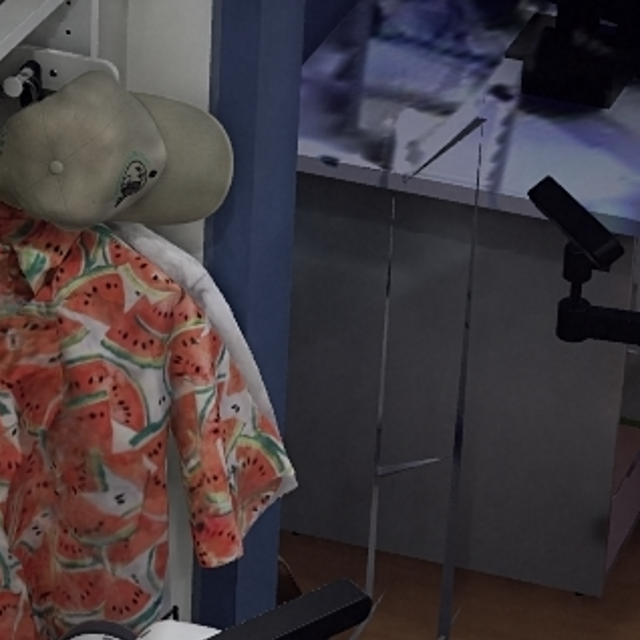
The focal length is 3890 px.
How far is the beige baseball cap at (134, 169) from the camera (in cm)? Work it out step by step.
Physical size ≈ 24.4 cm
Opposite edges: (6, 121), (223, 202)
Apparent size = sqrt((223 - 6)^2 + (202 - 121)^2) = 232 px
Distance from the camera = focal length * physical size / apparent size = 3890 * 24.4 / 232 = 409.1 cm
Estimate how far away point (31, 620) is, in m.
4.135
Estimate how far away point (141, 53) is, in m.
3.965
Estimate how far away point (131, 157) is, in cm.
387.7
